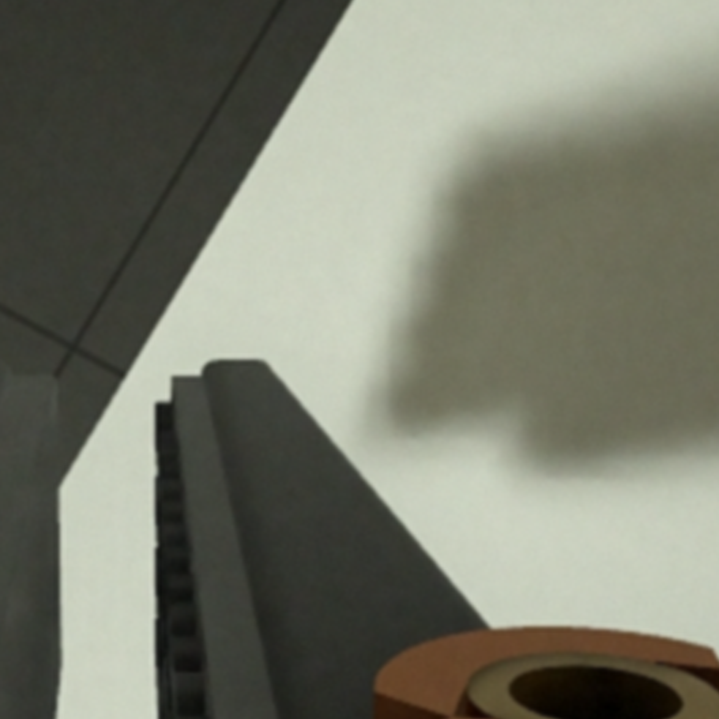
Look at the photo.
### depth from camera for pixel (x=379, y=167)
6.3 inches

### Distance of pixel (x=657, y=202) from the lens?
6.0 inches

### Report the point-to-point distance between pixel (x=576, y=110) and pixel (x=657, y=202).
0.5 inches

